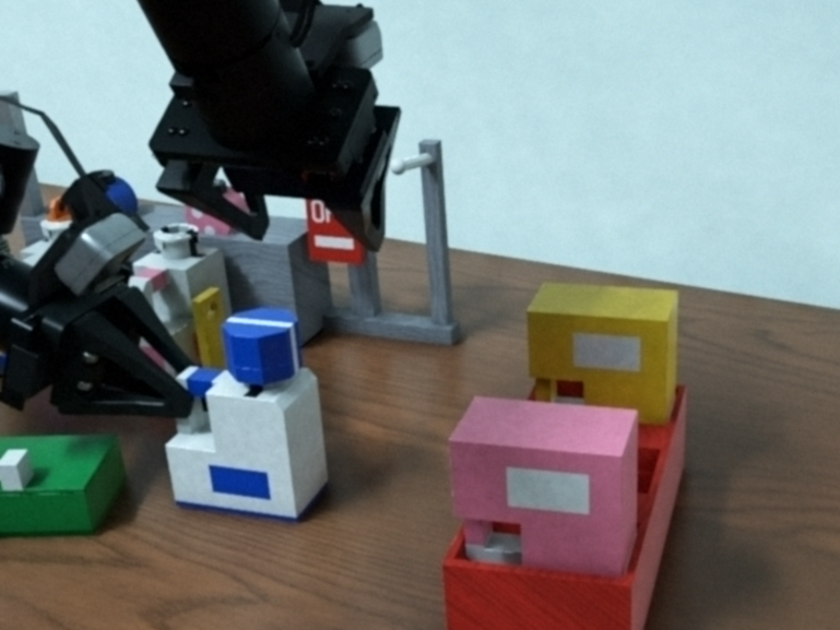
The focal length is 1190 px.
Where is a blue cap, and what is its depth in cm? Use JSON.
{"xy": [261, 343], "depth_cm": 69.1}
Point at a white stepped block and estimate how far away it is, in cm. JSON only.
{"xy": [249, 464], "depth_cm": 72.7}
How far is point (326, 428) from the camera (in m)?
0.85
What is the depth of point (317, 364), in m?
0.94
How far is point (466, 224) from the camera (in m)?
1.15
